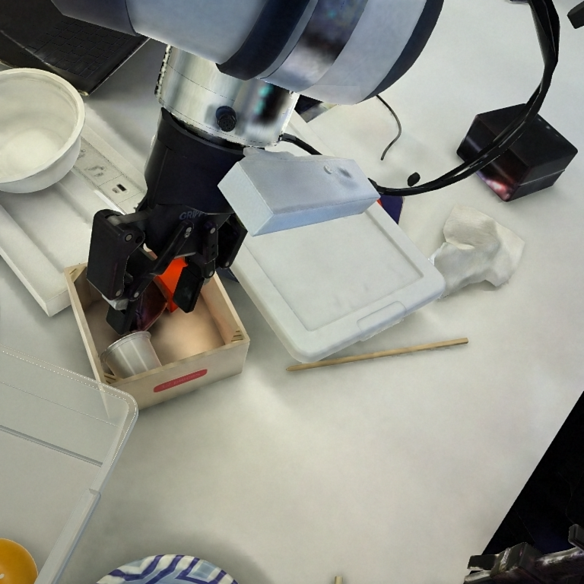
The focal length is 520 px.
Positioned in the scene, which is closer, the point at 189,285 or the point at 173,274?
the point at 189,285

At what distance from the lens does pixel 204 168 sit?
334mm

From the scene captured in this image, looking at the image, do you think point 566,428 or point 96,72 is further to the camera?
point 566,428

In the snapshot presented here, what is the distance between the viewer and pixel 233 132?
315 mm

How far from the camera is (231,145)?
333 mm

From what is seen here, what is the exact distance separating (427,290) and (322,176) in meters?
0.266

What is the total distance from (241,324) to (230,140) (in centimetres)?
20.4

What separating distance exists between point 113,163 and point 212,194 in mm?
365

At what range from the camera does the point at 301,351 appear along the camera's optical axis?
19.05 inches

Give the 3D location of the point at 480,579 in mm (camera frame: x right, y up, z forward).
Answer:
(154, -234, 426)

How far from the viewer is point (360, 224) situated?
60.0 cm

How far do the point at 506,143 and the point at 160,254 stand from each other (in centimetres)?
25.7

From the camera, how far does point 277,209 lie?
27.6 centimetres

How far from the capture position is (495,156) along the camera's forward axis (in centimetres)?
38.5

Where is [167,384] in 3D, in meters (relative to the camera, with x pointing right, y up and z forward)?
(-0.110, -0.082, 0.464)

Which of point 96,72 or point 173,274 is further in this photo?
point 96,72

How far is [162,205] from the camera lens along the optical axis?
1.148 feet

